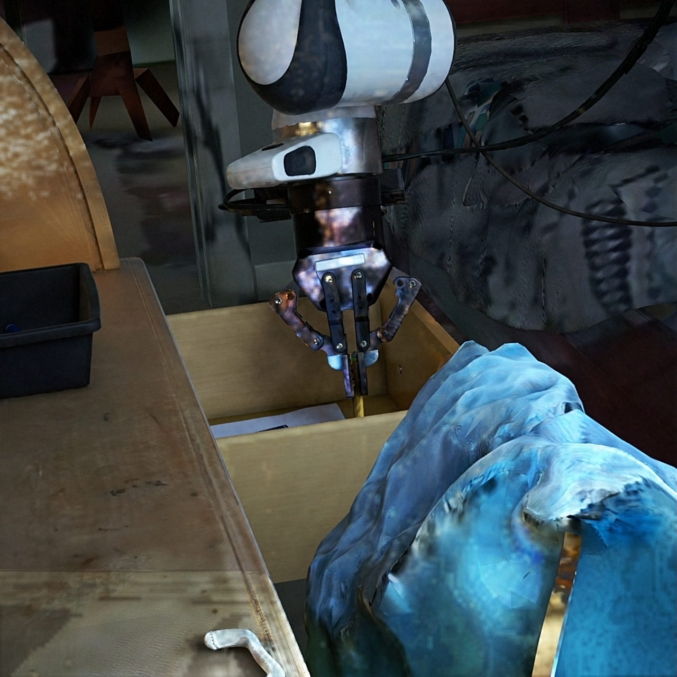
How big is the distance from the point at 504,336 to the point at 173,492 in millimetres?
2227

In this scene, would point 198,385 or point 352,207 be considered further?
point 198,385

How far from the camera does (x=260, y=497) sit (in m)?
1.178

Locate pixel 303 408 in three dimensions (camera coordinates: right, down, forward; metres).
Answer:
(-0.032, 0.065, 1.491)

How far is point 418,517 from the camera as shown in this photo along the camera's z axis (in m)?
0.896

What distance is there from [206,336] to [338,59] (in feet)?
1.248

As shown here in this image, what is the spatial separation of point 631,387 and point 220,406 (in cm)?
98.8

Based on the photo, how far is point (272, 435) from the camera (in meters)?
1.167

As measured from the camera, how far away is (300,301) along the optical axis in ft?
4.868

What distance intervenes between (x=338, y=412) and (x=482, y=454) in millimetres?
619

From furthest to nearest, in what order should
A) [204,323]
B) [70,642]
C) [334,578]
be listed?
[204,323]
[334,578]
[70,642]

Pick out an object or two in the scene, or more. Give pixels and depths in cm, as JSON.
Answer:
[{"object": "clothes hanger", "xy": [221, 639], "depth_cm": 76.7}]

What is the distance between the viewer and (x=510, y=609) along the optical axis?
76.9 centimetres

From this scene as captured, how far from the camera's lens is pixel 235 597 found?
0.819 metres

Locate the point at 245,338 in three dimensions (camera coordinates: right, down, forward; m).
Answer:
(-0.086, 0.000, 1.482)

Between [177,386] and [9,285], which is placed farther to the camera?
[9,285]

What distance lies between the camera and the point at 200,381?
1485 millimetres

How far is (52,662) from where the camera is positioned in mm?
769
